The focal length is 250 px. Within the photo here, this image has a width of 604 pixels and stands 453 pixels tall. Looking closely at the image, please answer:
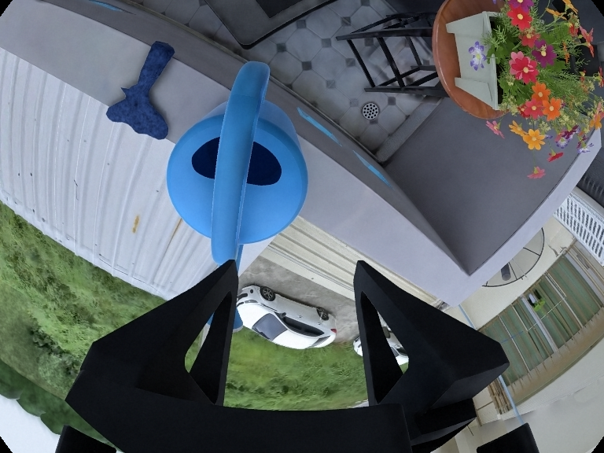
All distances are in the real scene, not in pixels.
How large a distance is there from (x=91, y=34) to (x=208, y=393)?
0.42m

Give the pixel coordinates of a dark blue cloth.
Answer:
[133, 104]

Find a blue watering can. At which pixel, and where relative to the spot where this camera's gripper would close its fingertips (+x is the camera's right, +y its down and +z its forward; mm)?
(236, 163), offset (-37, -59, 31)

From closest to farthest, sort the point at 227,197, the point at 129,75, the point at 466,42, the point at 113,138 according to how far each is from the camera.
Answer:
the point at 227,197 → the point at 129,75 → the point at 466,42 → the point at 113,138

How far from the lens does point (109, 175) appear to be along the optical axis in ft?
4.14

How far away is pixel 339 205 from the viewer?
39.0 centimetres

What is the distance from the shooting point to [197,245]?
1682mm

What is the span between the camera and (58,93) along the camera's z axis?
847mm

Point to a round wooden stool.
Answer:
(445, 57)

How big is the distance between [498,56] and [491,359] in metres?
0.42

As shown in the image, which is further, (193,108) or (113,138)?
(113,138)

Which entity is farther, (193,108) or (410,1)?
(410,1)

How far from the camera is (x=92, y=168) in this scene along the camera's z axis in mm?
1212

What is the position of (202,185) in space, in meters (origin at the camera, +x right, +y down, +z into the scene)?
(-0.083, -0.035, 0.199)

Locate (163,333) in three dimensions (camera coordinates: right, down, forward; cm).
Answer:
(-3.4, 2.6, 5.1)

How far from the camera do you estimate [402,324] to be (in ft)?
0.21

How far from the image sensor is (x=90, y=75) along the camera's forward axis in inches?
8.56

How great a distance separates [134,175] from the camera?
49.96 inches

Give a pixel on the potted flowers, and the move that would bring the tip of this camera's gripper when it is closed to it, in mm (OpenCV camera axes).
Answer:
(516, 67), offset (253, -207, 61)

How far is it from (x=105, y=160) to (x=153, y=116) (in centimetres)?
137.3

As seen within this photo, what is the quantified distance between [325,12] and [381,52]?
0.30 metres
